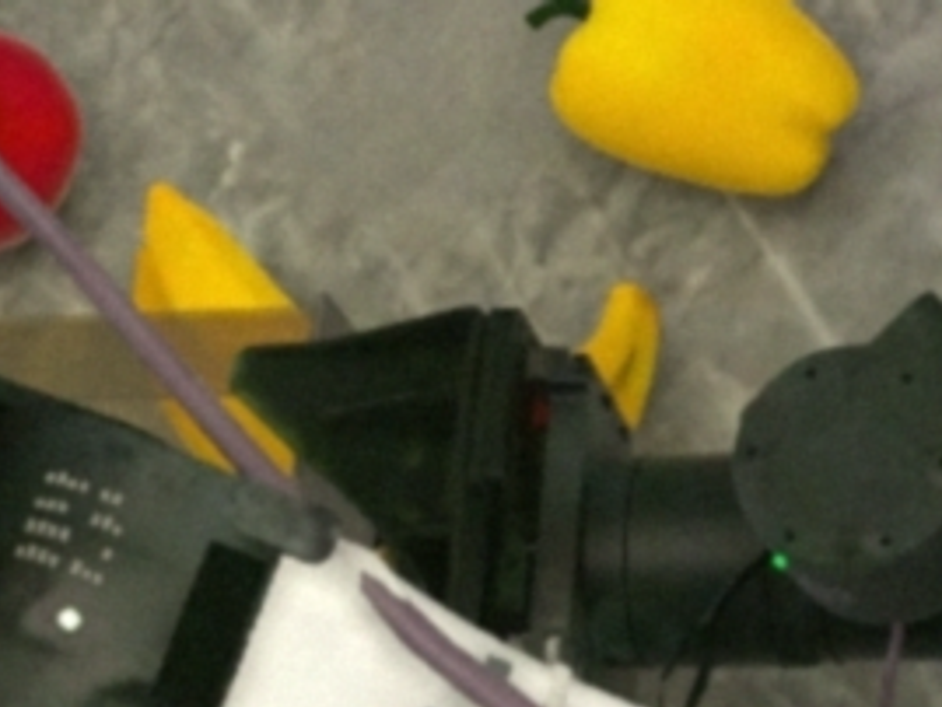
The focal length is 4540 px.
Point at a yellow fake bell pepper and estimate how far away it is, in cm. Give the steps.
Position in the image: (768, 113)
Opposite edges: (553, 98), (857, 98)
Span in pixels = 857 - 553 = 304 px
Actual span: about 9.4 cm
Depth = focal length * actual span / span in pixels = 4540 * 9.4 / 304 = 140.4 cm
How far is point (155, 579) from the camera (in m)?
0.853
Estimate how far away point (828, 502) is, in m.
1.095
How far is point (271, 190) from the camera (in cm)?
147.1
